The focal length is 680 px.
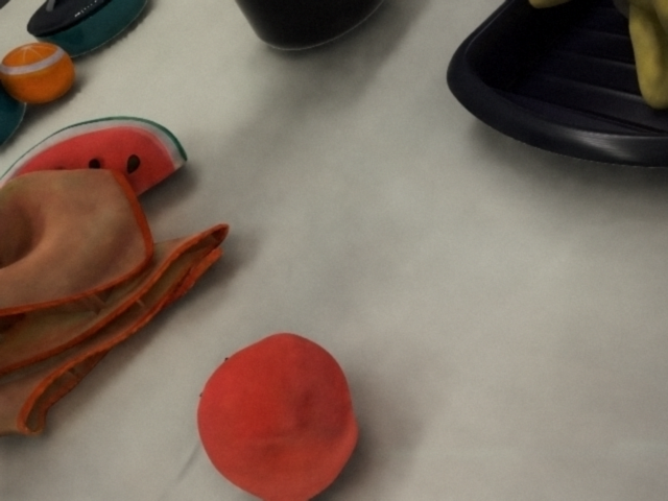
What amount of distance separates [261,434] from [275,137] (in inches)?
8.88

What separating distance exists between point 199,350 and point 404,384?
0.104 m

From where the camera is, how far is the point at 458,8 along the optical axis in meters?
0.401

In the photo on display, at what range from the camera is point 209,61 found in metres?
0.495

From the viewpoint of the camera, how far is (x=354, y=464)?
23.9 centimetres

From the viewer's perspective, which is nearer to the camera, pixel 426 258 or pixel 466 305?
pixel 466 305

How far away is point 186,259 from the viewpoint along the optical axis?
1.136ft

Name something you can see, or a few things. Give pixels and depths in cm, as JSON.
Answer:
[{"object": "red toy fruit", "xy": [304, 430], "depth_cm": 20.6}, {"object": "orange half toy", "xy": [25, 69], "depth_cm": 53.4}]

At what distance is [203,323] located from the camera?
31.9cm

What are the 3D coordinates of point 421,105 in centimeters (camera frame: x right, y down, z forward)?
(4.6, -7.6, 35.6)

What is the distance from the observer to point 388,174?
0.332 metres

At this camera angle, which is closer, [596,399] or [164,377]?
[596,399]

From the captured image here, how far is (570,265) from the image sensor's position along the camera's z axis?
255 mm

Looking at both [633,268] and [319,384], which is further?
[633,268]

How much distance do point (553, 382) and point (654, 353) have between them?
0.109ft

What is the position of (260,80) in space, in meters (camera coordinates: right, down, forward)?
(-0.048, -0.111, 0.445)

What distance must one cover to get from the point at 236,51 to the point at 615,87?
27.9 cm

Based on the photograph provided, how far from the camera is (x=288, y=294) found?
307 millimetres
